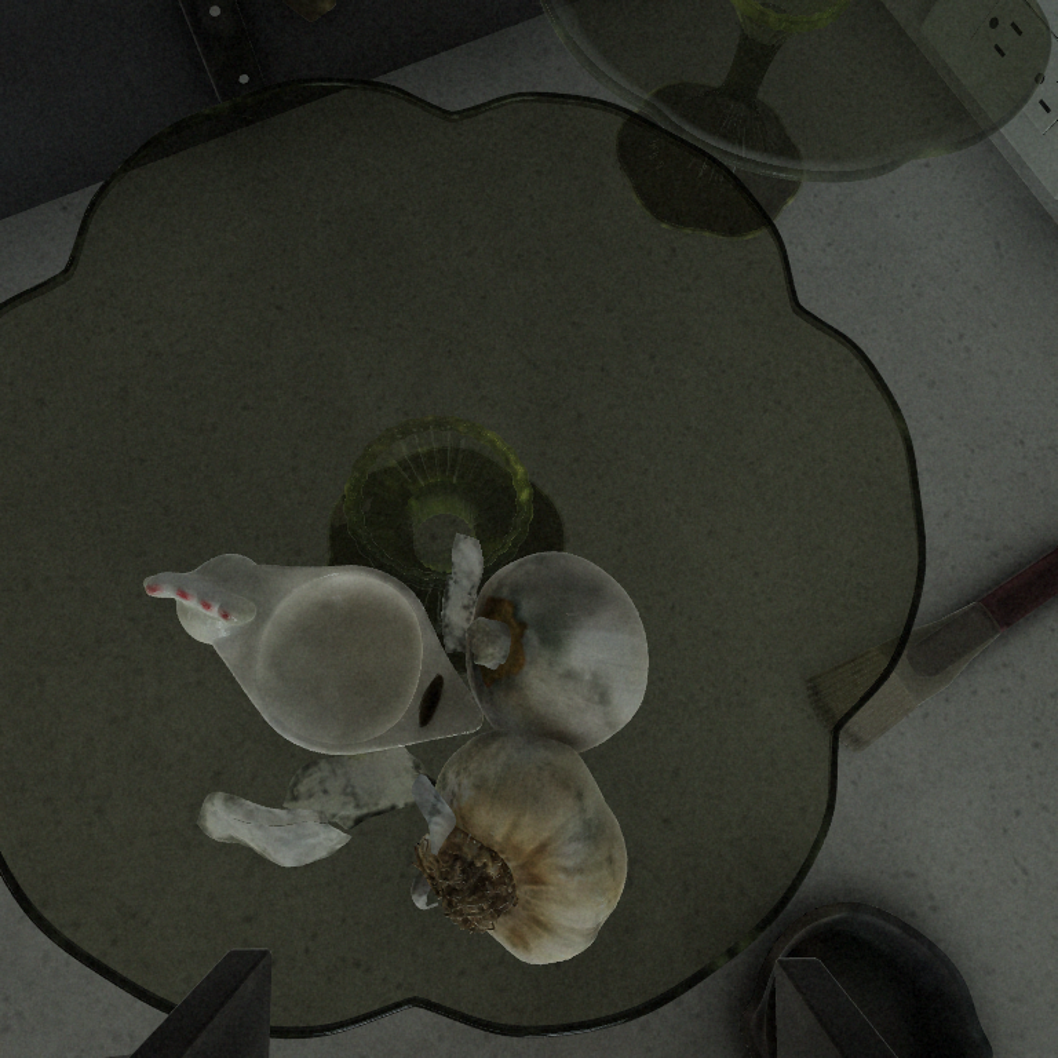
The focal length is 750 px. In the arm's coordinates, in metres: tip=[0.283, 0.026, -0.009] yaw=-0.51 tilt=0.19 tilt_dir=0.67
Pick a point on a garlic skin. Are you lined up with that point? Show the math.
Garlic skin: pixel (356, 792)
Going straight down, the gripper lands at: (516, 917)
Error right in the picture ≈ -0.043 m
Error up in the picture ≈ 0.026 m
Picture right, in the arm's axes = (cos(yaw), sin(yaw)) = (cos(-0.51), sin(-0.51)) = (0.873, -0.488)
Picture up, in the arm's axes = (-sin(yaw), cos(yaw)) = (0.488, 0.873)
Move = error right × picture right + error up × picture up = -0.043 × (0.873, -0.488) + 0.026 × (0.488, 0.873) = (-0.025, 0.044) m
New position = tip + move = (0.283, 0.026) + (-0.025, 0.044) = (0.258, 0.070) m
Distance to move = √((-0.025)² + 0.044²) = 0.051 m
Lined up (within 0.02 m)? 0.051 ≥ 0.02, so no
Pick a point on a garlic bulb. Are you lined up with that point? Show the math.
Garlic bulb: pixel (518, 843)
Going straight down, the gripper lands at: (516, 917)
Error right in the picture ≈ 0.000 m
Error up in the picture ≈ 0.018 m
Picture right, in the arm's axes = (cos(yaw), sin(yaw)) = (cos(-0.51), sin(-0.51)) = (0.873, -0.488)
Picture up, in the arm's axes = (-sin(yaw), cos(yaw)) = (0.488, 0.873)
Move = error right × picture right + error up × picture up = 0.000 × (0.873, -0.488) + 0.018 × (0.488, 0.873) = (0.009, 0.016) m
New position = tip + move = (0.283, 0.026) + (0.009, 0.016) = (0.292, 0.042) m
Distance to move = √(0.009² + 0.016²) = 0.018 m
Lined up (within 0.02 m)? 0.018 < 0.02, so yes
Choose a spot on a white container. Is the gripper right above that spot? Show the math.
White container: pixel (345, 683)
Going straight down, the gripper lands at: (516, 917)
Error right in the picture ≈ -0.047 m
Error up in the picture ≈ 0.056 m
Picture right, in the arm's axes = (cos(yaw), sin(yaw)) = (cos(-0.51), sin(-0.51)) = (0.873, -0.488)
Picture up, in the arm's axes = (-sin(yaw), cos(yaw)) = (0.488, 0.873)
Move = error right × picture right + error up × picture up = -0.047 × (0.873, -0.488) + 0.056 × (0.488, 0.873) = (-0.014, 0.072) m
New position = tip + move = (0.283, 0.026) + (-0.014, 0.072) = (0.269, 0.098) m
Distance to move = √((-0.014)² + 0.072²) = 0.073 m
Lined up (within 0.02 m)? 0.073 ≥ 0.02, so no
